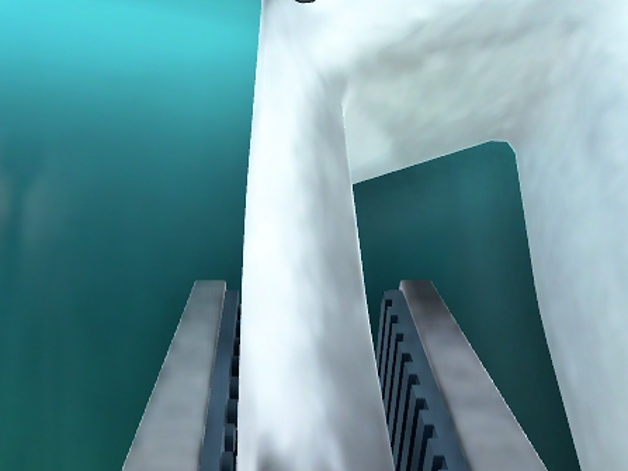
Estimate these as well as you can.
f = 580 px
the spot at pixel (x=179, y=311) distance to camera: 13.7 centimetres
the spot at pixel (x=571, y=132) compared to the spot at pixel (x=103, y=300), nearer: the spot at pixel (x=571, y=132)
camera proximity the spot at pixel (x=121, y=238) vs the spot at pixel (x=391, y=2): the spot at pixel (x=391, y=2)
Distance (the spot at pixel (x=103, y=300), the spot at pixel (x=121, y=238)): 1.6 centimetres
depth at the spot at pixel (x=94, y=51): 16.2 centimetres
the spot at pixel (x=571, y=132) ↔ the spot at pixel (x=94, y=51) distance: 12.7 centimetres
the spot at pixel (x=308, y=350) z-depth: 7.3 centimetres
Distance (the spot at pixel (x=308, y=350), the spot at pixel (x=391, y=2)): 6.0 centimetres
